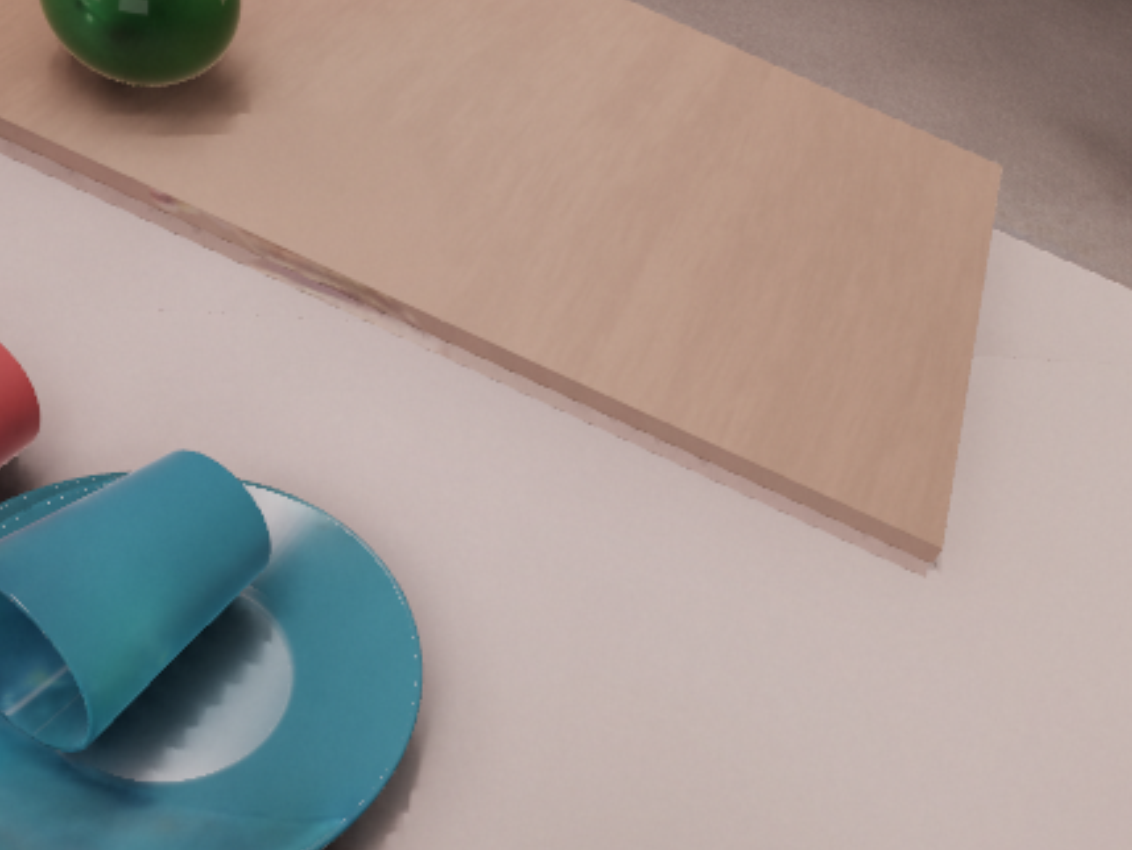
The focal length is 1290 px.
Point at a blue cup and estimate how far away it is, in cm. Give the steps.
Position in the image: (143, 555)
Edge pixels: (42, 519), (176, 655)
Span in the image = sqrt((176 - 42)^2 + (655 - 519)^2) = 191 px
True span: about 3.6 cm
Depth = focal length * true span / span in the image = 1290 * 3.6 / 191 = 24.3 cm
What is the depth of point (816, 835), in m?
0.303
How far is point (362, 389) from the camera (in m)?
0.356
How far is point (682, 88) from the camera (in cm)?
50.5
